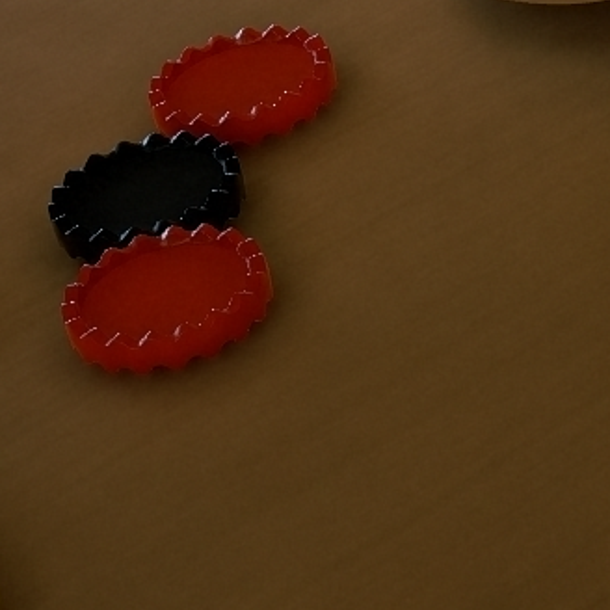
How much distance separates the camera from the red disc seen at 149,313?
Answer:
44cm
In this picture, how far from the camera is the surface at 145,300?
Answer:
44cm
Is the surface at 291,88 farther from the camera than the surface at 145,432, or is it the other way around?
Answer:
the surface at 291,88
What's the z-distance of the black disc seen at 188,190 from the camera?
Answer:
47cm
Work out how far the surface at 542,328 is from the camera's viewpoint.
Answer:
42cm
The surface at 194,82 closer than the surface at 203,397?
Answer:
no
The black disc seen at 188,190 is how far from the red disc seen at 149,313?
Answer:
4cm
Estimate the distance from the camera to the surface at 311,116.
Answer:
49cm
